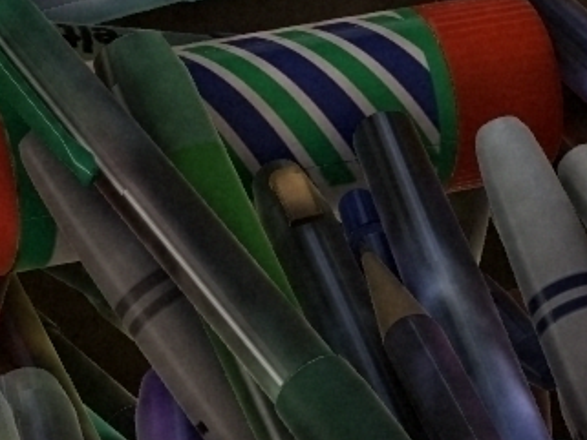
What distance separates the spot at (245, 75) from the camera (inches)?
~24.1 inches
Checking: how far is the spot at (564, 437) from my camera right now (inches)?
~25.3 inches
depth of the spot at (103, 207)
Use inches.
~23.0 inches
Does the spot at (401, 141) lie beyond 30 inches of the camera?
Nope
